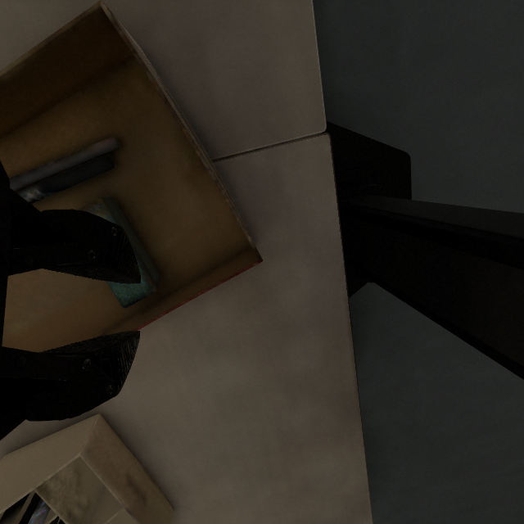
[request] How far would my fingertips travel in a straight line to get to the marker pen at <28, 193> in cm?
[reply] approximately 17.6 cm
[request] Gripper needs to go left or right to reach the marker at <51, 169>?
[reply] left
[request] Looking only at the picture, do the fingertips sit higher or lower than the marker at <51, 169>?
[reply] lower
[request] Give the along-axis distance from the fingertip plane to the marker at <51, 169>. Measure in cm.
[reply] approximately 3.8 cm
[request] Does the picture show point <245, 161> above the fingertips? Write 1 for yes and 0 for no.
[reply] 1
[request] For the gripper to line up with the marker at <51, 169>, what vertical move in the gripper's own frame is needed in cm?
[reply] up: 13.0 cm
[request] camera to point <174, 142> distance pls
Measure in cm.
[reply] approximately 27.6 cm
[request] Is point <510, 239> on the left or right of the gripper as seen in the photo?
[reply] right
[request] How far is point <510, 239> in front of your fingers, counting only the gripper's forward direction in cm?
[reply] approximately 11.4 cm
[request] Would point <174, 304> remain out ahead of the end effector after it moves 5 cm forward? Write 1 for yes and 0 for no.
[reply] 1
